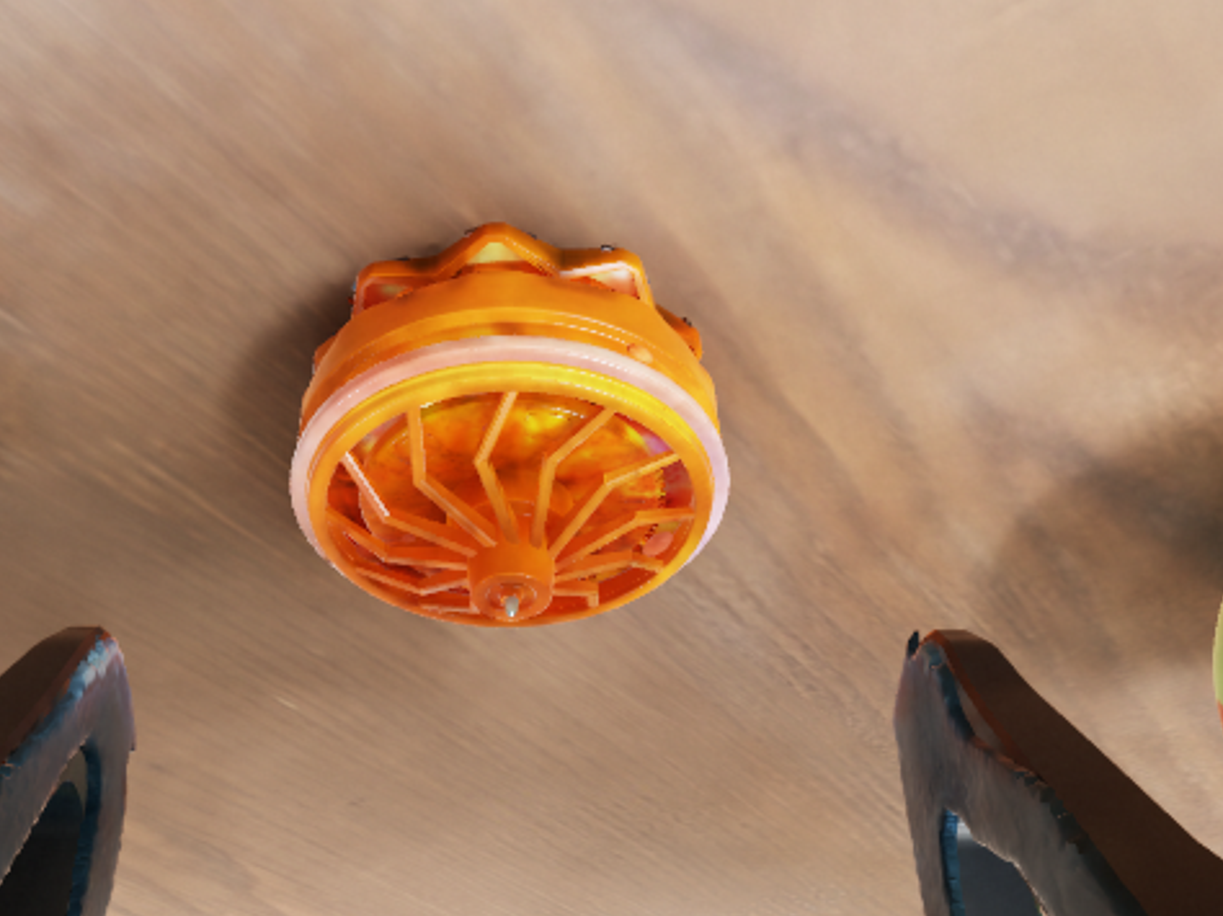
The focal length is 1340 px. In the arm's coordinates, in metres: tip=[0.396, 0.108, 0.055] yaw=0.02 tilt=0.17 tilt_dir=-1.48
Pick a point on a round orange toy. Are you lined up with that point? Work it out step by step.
Round orange toy: pixel (594, 408)
Going straight down, the gripper lands at: (514, 432)
Error right in the image ≈ 0.009 m
Error up in the image ≈ 0.002 m
Image right, in the arm's axes = (cos(yaw), sin(yaw)) = (cos(0.02), sin(0.02)) = (1.000, 0.020)
Image up, in the arm's axes = (-sin(yaw), cos(yaw)) = (-0.020, 1.000)
Move = error right × image right + error up × image up = 0.009 × (1.000, 0.020) + 0.002 × (-0.020, 1.000) = (0.009, 0.002) m
New position = tip + move = (0.396, 0.108) + (0.009, 0.002) = (0.405, 0.110) m
Length of the move = √(0.009² + 0.002²) = 0.009 m
Lined up (within 0.02 m)? 0.009 < 0.02, so yes
